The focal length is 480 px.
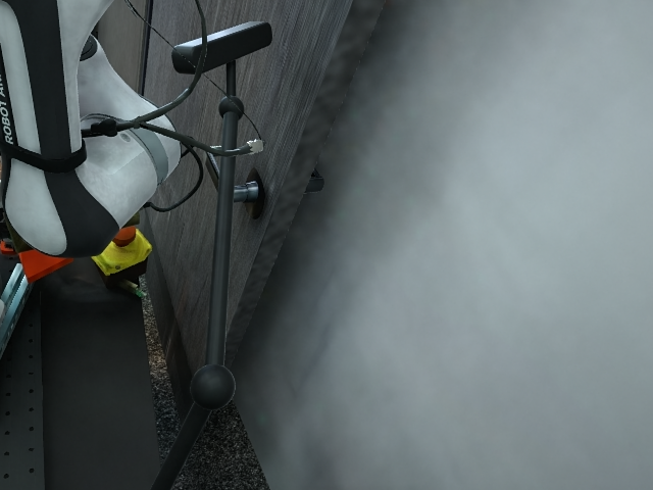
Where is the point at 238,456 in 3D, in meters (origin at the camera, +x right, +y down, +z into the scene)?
(-0.267, 0.640, 1.450)

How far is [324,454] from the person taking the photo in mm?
1123

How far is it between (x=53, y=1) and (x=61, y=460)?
525 millimetres

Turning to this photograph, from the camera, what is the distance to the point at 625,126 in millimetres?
515

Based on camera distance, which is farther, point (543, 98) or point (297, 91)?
point (297, 91)

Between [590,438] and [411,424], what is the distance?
32.1cm

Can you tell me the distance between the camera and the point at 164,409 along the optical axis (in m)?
1.466

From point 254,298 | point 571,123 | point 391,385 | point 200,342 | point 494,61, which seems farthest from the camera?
point 200,342

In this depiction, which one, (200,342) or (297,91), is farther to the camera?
(200,342)

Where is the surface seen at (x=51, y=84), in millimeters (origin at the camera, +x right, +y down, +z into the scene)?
(-187, -109, 319)

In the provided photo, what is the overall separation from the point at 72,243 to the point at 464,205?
1.668 feet

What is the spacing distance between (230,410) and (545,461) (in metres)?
1.098

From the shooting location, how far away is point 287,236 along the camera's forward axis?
1.123m

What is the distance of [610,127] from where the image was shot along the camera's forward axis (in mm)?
526

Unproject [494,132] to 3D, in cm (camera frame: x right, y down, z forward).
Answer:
(21.7, -14.6, 64.0)

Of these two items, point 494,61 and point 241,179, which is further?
point 241,179

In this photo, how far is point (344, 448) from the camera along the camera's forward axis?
1050 mm

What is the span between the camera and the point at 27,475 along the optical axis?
1.777 feet

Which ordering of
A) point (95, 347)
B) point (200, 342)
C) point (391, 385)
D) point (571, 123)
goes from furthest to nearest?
point (200, 342) > point (391, 385) > point (95, 347) > point (571, 123)

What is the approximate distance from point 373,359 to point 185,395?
71.0 centimetres

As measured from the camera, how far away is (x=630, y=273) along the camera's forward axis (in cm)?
53.2

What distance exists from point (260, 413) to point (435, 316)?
2.673ft

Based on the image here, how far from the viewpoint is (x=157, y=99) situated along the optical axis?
54.97 inches
